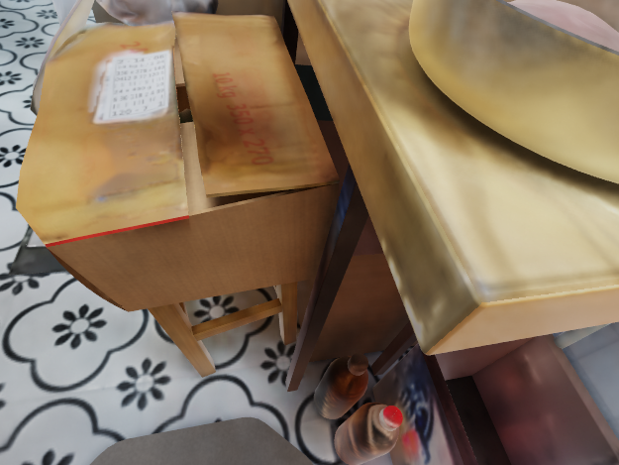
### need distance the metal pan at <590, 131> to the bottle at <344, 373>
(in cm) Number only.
56.1

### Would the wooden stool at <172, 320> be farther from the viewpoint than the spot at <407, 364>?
nope

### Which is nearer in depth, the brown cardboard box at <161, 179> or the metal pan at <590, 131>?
metal pan

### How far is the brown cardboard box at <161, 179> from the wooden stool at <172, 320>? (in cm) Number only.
29.1

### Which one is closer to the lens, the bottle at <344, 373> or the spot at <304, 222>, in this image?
spot at <304, 222>

